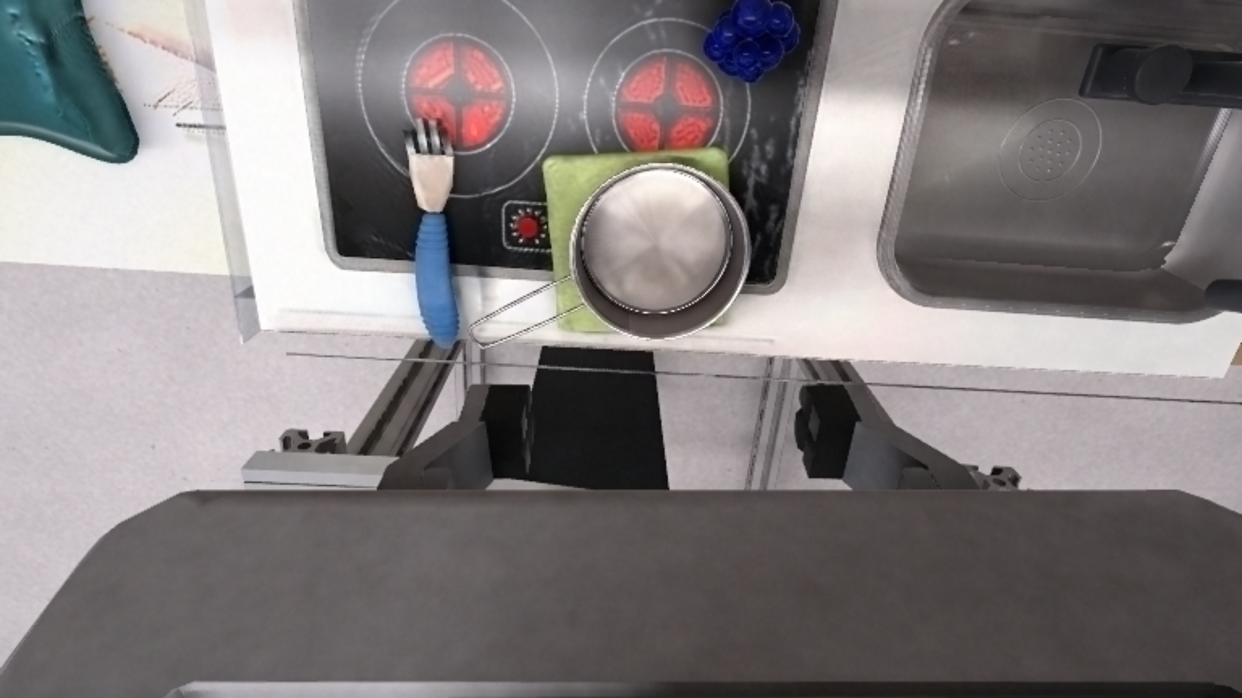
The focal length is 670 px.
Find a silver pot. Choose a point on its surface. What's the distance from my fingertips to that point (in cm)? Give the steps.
Where the fingertips would meet: at (664, 402), depth ~ 17.3 cm
Silver pot: at (676, 278), depth ~ 40.5 cm
Ahead = object depth - fingertip depth = 40.5 - 17.3 = 23.2 cm
Right of the fingertips ~ 2.2 cm
Down from the fingertips ~ -5.6 cm
Straight-line distance = sqrt(ahead**2 + right**2 + down**2) = sqrt(23.2**2 + 2.2**2 + (-5.6)**2) = 24.0 cm
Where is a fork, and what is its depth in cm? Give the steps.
Location: (434, 248)
Edge pixels: (429, 153), (445, 348)
Apparent size = sqrt((445 - 429)**2 + (348 - 153)**2) = 196 px
Actual size ~ 11.8 cm
Distance = focal length * actual size / apparent size = 670 * 11.8 / 196 = 40.3 cm
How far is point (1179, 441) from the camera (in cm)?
109.9
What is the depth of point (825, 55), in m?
0.360
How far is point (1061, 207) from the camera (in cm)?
45.3
